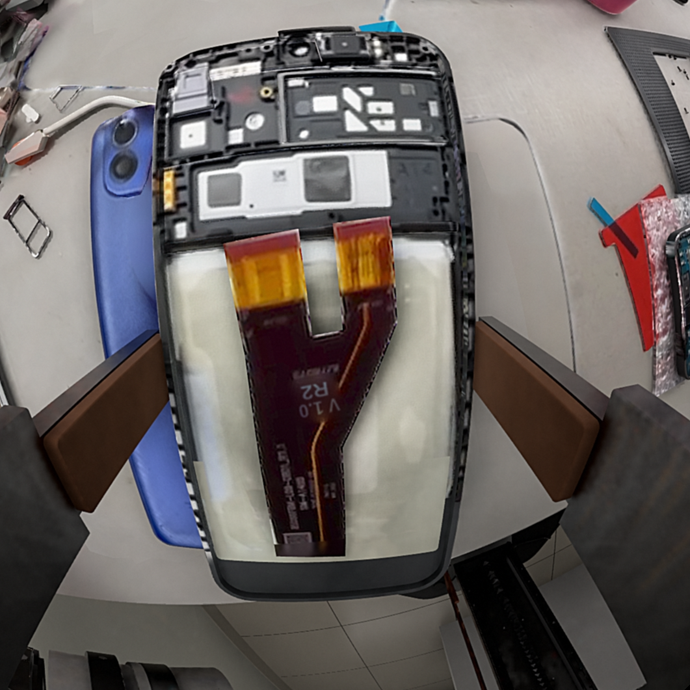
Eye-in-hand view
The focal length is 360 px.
Operator: I'd like to know which is nearer the camera: the red flat sheet @ [640, 266] or the spot at [293, 653].
Robot: the red flat sheet @ [640, 266]
Operator: In this photo, does the black square screw mat @ [683, 173] lie less than 30 cm from the point the shot was taken from?
Robot: yep
Operator: From the camera, how far is the spot at [484, 636]?
Robot: 47.5 cm
Operator: Let me check the distance from the spot at [558, 441] to the red flat sheet @ [640, 266].
Robot: 13.5 cm
Operator: How far back from the lens is the spot at [93, 629]?
Robot: 55.1 cm
Operator: I'd like the distance from the camera to the spot at [421, 494].
Robot: 9.1 cm
Operator: I want to know how far the spot at [350, 261] is from the camera.
Robot: 6.6 cm
